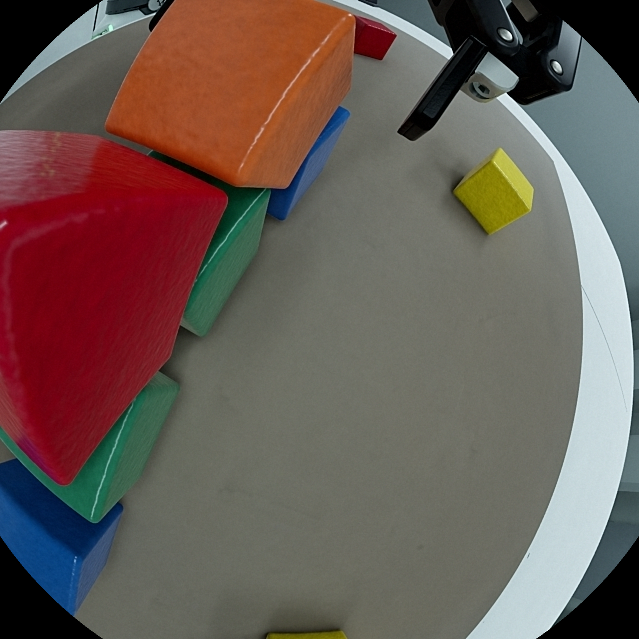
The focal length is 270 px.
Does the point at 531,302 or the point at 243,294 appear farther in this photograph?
the point at 531,302

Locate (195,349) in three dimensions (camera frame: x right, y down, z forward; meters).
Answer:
(-0.053, 0.013, 0.105)

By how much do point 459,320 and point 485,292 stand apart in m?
0.043

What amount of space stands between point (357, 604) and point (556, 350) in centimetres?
28.5

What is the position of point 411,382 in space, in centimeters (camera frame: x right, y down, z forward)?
(4.9, 3.3, 13.3)

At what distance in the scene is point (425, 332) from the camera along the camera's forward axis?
0.143 metres

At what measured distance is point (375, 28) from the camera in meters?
0.176

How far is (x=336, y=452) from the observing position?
0.373ft

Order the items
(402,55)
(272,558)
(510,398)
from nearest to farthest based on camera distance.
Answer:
(272,558) → (510,398) → (402,55)

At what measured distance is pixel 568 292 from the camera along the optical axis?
0.239 meters

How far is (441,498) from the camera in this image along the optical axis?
0.409 ft

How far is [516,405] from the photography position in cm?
16.0

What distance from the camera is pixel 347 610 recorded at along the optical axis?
91mm

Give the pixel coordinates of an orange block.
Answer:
(246, 129)

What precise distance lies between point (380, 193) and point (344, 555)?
0.707 ft

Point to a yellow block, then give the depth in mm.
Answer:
(510, 194), 147 mm

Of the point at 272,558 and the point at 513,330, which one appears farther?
the point at 513,330

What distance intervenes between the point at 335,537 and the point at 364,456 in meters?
0.048

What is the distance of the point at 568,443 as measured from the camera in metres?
0.190
